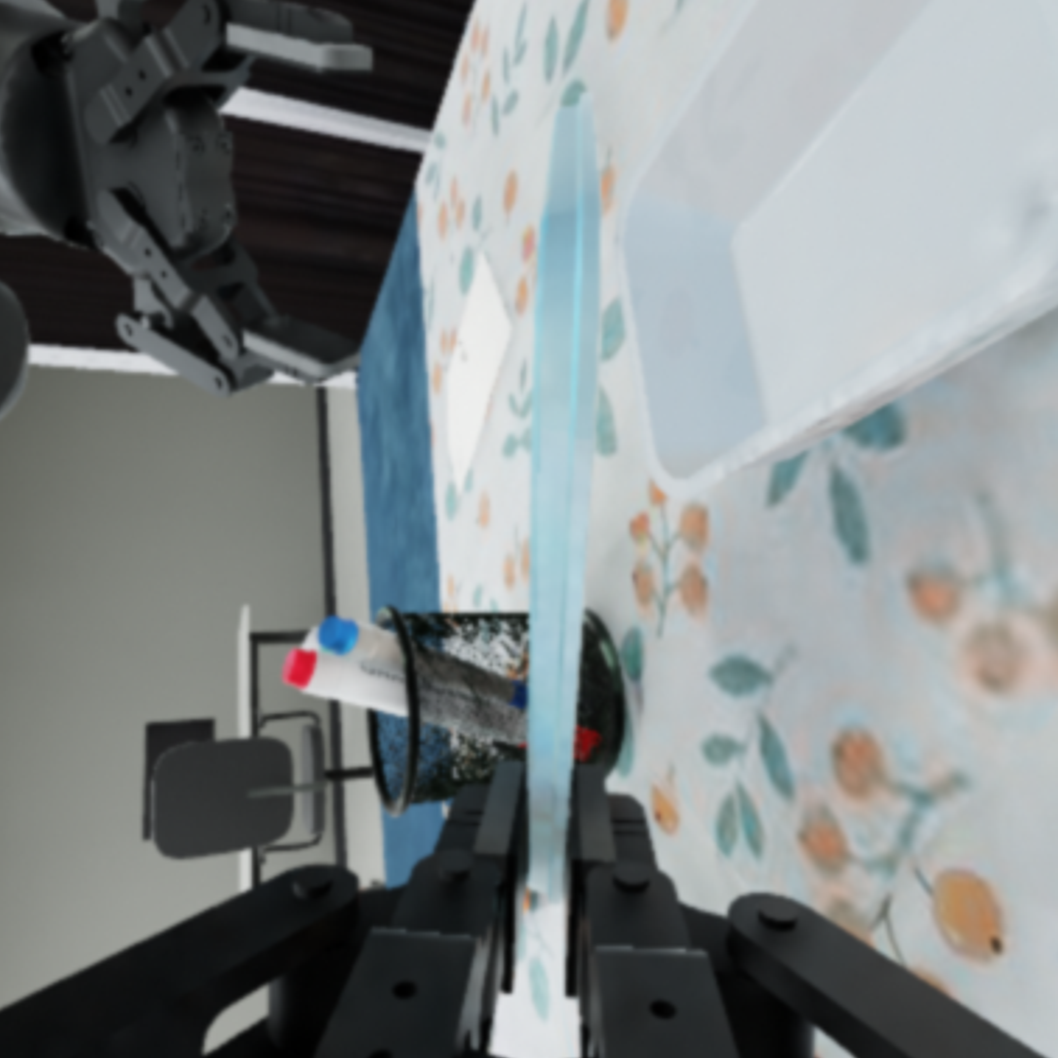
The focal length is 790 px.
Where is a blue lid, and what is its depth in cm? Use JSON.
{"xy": [563, 239], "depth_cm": 9.1}
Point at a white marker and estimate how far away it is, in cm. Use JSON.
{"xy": [312, 675], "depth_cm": 29.1}
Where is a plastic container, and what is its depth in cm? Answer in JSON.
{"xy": [1011, 149], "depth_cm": 17.7}
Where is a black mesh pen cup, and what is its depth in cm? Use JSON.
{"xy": [424, 796], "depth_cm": 32.5}
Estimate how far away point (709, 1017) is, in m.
0.075
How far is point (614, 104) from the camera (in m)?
0.356
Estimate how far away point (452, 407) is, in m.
0.585
